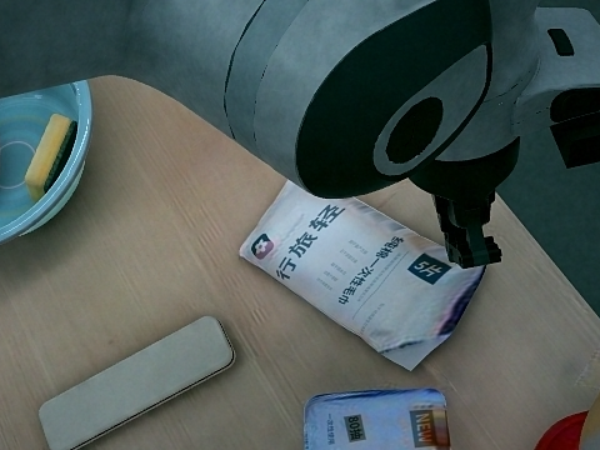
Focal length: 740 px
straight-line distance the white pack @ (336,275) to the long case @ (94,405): 227mm.
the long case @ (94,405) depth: 602mm.
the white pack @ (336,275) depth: 607mm.
